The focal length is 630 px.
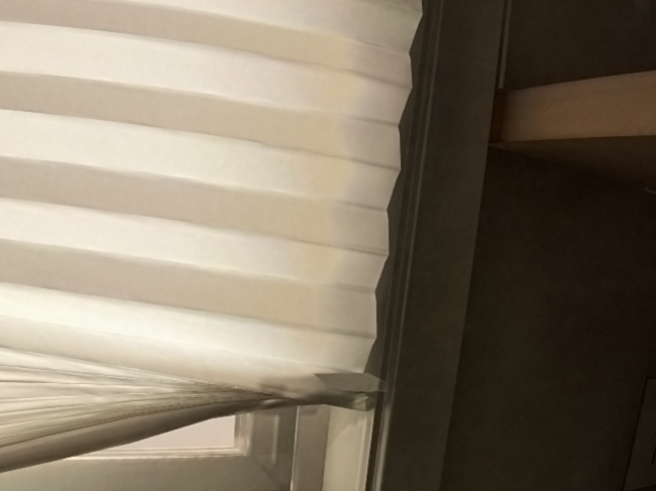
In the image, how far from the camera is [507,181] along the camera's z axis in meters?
0.47

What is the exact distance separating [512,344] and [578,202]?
13.4 centimetres

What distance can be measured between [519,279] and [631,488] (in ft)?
0.94

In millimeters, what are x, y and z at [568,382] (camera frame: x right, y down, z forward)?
(210, 117, 517)

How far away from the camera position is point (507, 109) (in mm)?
433

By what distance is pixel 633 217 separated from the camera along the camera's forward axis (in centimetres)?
53.3

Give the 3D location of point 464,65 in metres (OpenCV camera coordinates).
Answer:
(0.092, -0.127, 0.423)

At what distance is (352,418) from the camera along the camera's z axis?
0.46 meters

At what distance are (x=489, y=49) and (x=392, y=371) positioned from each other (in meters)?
0.24

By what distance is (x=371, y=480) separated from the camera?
0.43 m

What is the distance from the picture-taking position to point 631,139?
33.5cm

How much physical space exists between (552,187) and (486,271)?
9.3 cm

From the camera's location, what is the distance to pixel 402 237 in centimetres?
42.6

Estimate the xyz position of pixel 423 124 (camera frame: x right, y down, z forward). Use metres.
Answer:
(0.063, -0.082, 0.418)

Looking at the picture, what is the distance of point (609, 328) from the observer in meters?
0.53

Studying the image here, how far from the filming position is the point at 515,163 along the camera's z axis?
472 mm
